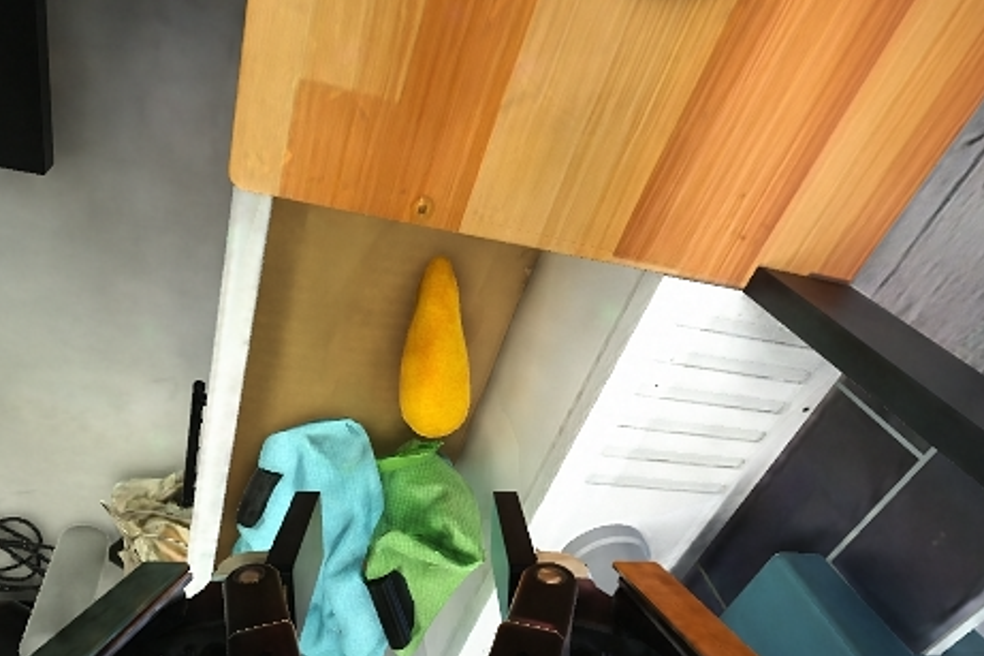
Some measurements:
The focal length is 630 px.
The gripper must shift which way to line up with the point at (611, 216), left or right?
right
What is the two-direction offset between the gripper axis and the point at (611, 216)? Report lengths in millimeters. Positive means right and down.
[71, -80]
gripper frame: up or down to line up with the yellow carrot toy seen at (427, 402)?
down
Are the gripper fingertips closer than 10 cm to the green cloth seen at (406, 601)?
No
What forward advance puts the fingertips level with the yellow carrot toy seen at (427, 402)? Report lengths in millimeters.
155
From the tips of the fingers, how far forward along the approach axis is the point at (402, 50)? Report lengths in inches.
1.3
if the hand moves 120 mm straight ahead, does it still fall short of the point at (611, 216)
No
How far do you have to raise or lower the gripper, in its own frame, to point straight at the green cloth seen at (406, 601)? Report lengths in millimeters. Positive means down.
134
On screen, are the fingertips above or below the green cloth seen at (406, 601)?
Above
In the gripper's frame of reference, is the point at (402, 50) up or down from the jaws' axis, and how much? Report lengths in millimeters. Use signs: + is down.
-129
